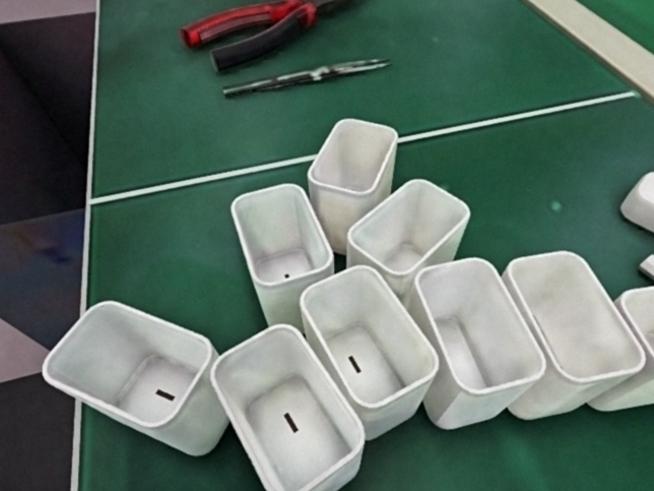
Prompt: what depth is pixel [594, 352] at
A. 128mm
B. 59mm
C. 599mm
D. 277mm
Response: A

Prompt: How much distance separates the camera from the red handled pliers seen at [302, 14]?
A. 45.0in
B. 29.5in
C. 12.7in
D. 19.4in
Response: C

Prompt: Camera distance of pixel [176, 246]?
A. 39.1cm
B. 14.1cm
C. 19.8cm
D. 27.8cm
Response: C

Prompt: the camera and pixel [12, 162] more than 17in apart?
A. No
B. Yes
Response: B

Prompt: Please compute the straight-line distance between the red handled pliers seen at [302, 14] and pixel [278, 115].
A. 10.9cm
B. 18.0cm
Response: A

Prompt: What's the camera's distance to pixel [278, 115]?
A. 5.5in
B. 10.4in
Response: B

